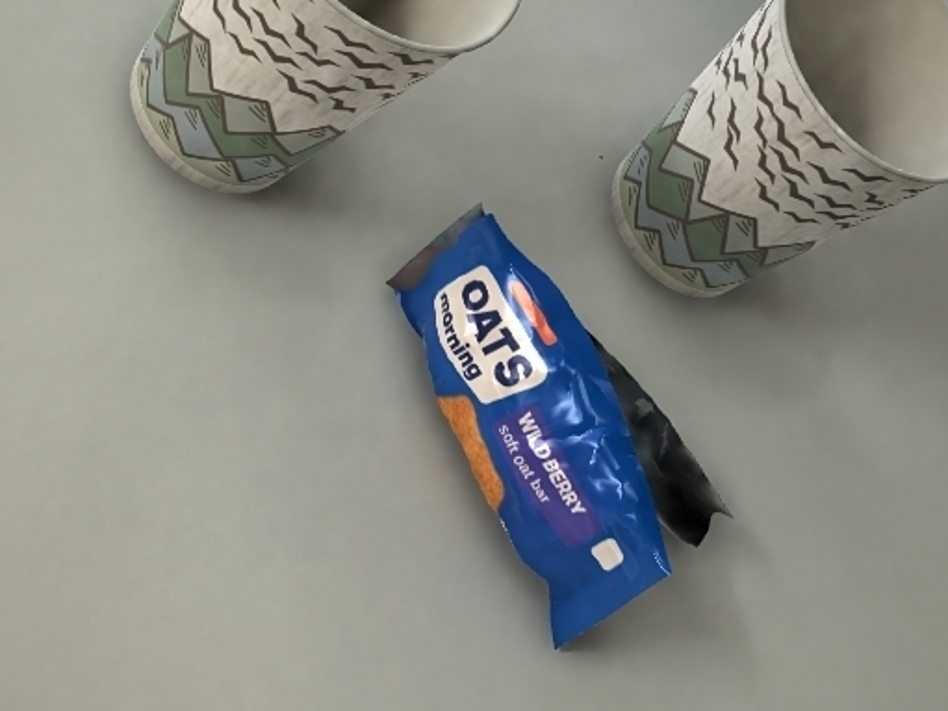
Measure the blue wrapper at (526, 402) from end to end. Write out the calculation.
Actual span: about 12.8 cm
Endpoints: (425, 247), (647, 588)
Span in the image = sqrt((647 - 425)^2 + (588 - 247)^2) = 407 px
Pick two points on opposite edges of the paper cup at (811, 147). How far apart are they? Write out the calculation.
Actual span: about 7.5 cm
Endpoints: (711, 61), (885, 211)
Span in the image = sqrt((885 - 711)^2 + (211 - 61)^2) = 230 px
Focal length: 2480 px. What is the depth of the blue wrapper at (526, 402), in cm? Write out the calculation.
Depth = focal length * actual span / span in the image = 2480 * 12.8 / 407 = 78.0 cm
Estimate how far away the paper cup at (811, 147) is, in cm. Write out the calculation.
Depth = focal length * actual span / span in the image = 2480 * 7.5 / 230 = 80.9 cm
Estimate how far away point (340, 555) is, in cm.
73.6
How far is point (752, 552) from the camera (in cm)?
82.4
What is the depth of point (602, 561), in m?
0.748
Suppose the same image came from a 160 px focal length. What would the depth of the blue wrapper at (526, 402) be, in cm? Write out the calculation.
Depth = focal length * actual span / span in the image = 160 * 12.8 / 407 = 5.0 cm
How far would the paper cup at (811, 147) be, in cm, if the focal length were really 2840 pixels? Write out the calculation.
Depth = focal length * actual span / span in the image = 2840 * 7.5 / 230 = 92.6 cm
